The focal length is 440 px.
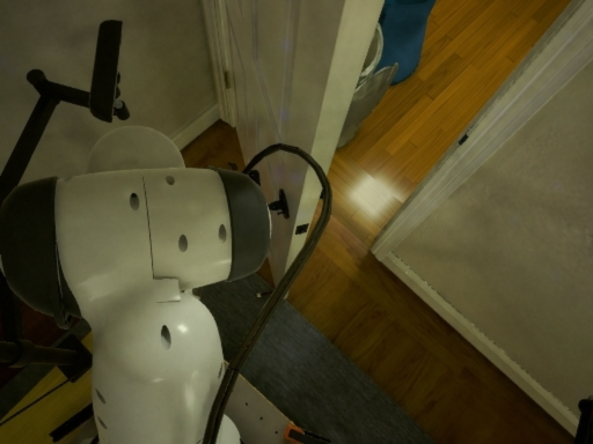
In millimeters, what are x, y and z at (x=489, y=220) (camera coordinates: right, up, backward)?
(496, 4, -1130)

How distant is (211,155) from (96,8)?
87.2 centimetres

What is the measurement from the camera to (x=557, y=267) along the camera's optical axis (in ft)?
3.504

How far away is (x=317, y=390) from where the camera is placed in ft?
5.404

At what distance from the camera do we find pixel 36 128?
76.7 centimetres

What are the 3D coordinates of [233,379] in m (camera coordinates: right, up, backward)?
(-0.045, -0.113, -0.314)

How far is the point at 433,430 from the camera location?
1636 millimetres

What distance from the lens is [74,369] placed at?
0.871 m

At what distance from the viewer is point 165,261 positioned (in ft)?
1.113

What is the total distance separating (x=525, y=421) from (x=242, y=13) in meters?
1.722

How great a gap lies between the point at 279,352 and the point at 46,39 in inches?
49.18

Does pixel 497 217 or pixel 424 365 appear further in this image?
pixel 424 365

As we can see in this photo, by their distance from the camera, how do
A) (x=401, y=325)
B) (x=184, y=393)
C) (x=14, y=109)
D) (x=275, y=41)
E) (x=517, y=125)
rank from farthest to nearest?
(x=401, y=325) → (x=14, y=109) → (x=517, y=125) → (x=275, y=41) → (x=184, y=393)

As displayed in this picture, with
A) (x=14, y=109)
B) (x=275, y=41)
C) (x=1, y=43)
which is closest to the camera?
(x=275, y=41)

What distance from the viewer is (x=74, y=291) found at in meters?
0.321

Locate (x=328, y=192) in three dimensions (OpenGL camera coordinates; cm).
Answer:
(3.3, 3.1, -45.5)

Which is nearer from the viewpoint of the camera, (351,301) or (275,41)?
(275,41)

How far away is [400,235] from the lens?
5.017 ft

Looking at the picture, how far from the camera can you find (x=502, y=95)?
836 millimetres

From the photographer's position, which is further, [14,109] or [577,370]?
[577,370]

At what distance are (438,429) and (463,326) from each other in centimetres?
39.3

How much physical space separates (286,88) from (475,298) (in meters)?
1.131

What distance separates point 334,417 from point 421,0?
1639 mm
